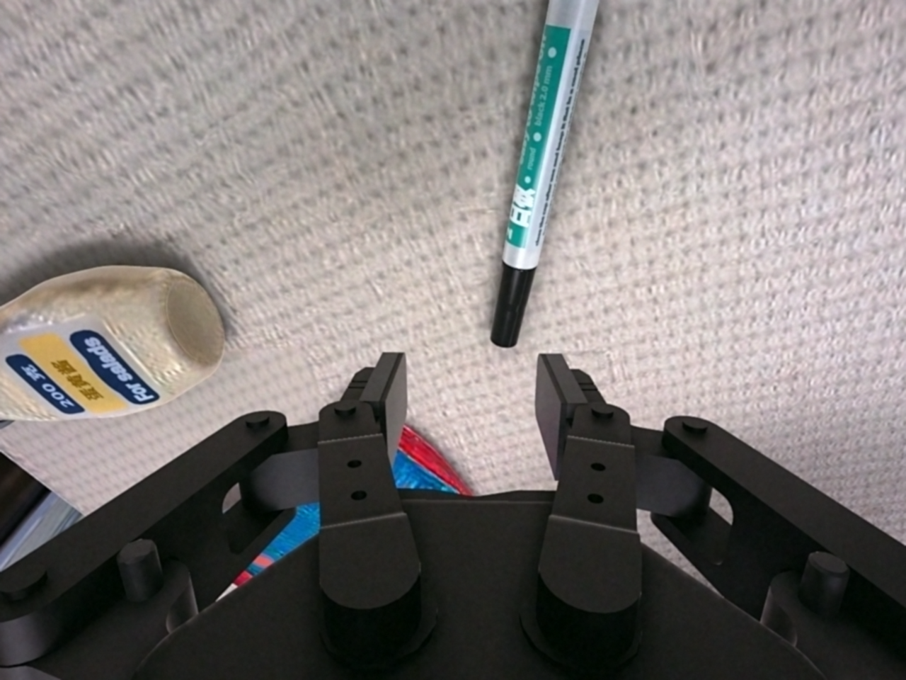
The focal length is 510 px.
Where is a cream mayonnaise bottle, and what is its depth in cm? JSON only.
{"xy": [124, 333], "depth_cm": 21.8}
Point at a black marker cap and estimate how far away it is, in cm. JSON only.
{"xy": [505, 310], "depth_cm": 24.0}
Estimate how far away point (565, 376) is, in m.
0.138
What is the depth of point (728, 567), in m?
0.095
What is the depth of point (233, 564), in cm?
10.0
